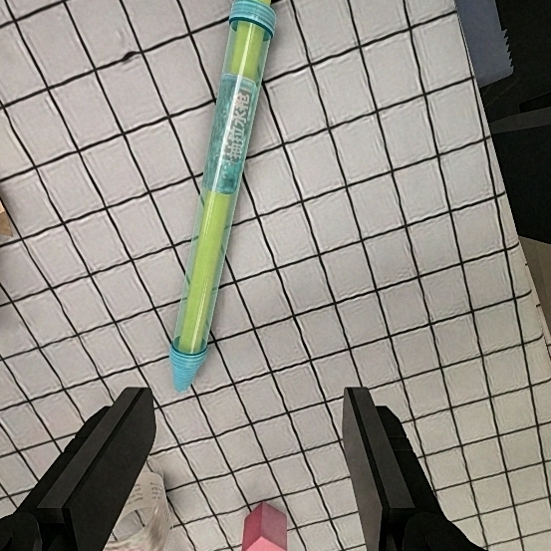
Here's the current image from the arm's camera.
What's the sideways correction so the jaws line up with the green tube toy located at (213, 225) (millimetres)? 40 mm left
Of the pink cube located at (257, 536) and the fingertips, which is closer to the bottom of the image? the pink cube located at (257, 536)
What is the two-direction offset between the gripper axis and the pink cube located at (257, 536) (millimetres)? 14 mm left and 266 mm down
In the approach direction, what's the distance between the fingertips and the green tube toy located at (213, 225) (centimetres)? 13.6 cm
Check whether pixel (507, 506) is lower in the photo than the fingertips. yes
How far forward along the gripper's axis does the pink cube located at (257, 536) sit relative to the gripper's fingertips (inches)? 5.3 in
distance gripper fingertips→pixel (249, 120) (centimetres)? 18.1 cm
